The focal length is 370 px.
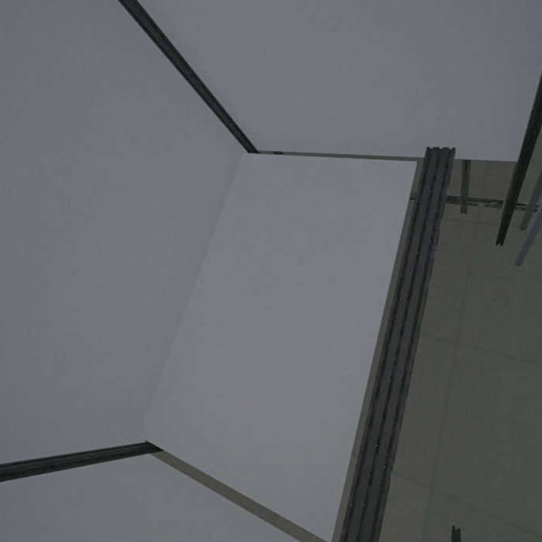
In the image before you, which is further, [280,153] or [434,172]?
[280,153]

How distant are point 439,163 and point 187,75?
86.8 cm

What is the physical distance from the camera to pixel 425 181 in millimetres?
1167

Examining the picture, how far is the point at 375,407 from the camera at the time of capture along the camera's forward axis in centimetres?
105.5

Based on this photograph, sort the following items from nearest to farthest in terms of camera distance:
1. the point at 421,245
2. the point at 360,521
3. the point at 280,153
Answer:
the point at 360,521
the point at 421,245
the point at 280,153

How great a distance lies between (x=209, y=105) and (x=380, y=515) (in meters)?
1.343

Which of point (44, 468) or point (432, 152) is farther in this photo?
point (432, 152)

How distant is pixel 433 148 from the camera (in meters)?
1.174

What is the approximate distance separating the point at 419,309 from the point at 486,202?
88.9 centimetres

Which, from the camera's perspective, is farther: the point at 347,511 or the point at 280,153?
the point at 280,153

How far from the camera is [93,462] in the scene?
3.874ft

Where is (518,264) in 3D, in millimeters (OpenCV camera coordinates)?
(1118, -36, 1626)

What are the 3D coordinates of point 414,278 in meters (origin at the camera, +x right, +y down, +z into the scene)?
(0.435, 0.015, 1.100)

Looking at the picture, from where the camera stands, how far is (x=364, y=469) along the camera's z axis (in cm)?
101.9

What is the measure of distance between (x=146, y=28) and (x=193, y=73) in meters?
0.193

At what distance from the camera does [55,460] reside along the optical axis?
1.072m

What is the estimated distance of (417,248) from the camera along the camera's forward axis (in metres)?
1.112

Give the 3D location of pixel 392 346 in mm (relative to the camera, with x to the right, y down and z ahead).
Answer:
(350, 207, 1069)

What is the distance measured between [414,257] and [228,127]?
857 mm

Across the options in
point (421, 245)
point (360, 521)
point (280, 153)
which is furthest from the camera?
point (280, 153)

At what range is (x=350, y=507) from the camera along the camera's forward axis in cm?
101.1

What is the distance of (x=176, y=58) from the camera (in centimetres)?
110.9

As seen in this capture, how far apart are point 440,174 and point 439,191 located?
6.2cm
